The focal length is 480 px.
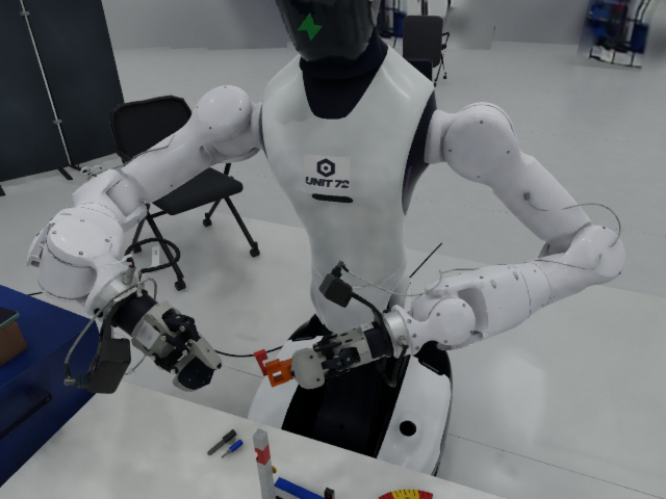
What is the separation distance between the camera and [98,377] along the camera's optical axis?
554 mm

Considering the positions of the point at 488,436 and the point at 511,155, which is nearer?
the point at 511,155

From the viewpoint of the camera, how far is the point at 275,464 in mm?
909

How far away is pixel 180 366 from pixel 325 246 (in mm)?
443

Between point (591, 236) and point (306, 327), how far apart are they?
45.08 inches

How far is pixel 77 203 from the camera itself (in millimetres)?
875

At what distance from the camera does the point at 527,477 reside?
5.419 ft

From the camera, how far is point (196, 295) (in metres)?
2.569

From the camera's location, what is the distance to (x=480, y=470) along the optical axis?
1.677 m

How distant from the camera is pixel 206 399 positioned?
1957 mm

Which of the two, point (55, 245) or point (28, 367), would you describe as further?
point (28, 367)

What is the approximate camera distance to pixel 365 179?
32.24 inches

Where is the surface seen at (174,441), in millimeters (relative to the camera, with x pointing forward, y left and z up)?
(957, 314, -380)

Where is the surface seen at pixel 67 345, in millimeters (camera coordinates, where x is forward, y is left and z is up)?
(1000, 550, -199)

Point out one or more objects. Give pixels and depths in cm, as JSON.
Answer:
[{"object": "orange block", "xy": [275, 365], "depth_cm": 72.5}, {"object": "column", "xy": [267, 468], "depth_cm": 64.7}]

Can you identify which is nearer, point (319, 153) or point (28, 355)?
point (319, 153)

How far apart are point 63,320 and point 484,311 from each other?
34.49 inches

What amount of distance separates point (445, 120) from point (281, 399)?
1.019m
